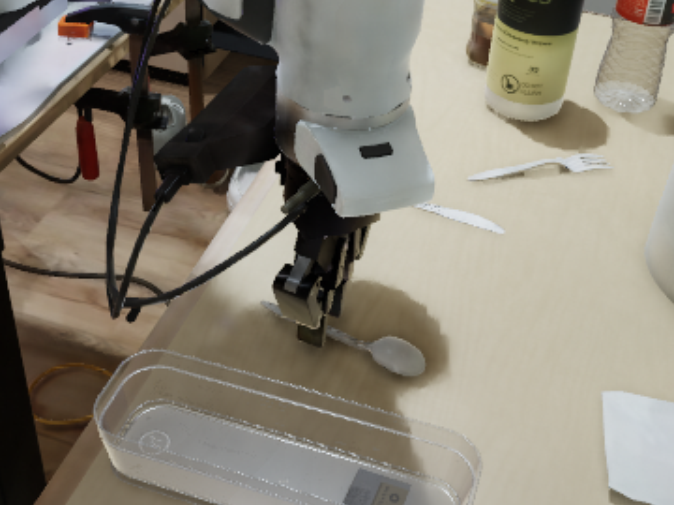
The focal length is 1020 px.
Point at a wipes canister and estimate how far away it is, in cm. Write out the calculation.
Pixel: (534, 66)
Edges: (494, 20), (578, 33)
Size in pixels = √((578 - 494)² + (33 - 20)²) = 85 px
Physical size ≈ 8.5 cm
Depth = focal length × physical size / size in pixels = 1020 × 8.5 / 85 = 102.0 cm
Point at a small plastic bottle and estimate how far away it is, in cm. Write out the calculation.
Pixel: (637, 23)
Edges: (610, 17), (673, 33)
Size in pixels = √((673 - 610)² + (33 - 17)²) = 65 px
Physical size ≈ 6.6 cm
Depth = focal length × physical size / size in pixels = 1020 × 6.6 / 65 = 103.6 cm
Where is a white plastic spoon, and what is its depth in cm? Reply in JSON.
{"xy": [394, 352], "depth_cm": 78.1}
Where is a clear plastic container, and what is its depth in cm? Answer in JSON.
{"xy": [263, 440], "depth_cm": 71.6}
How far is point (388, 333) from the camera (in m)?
0.815
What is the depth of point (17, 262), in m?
1.981
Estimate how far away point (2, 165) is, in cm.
91.4
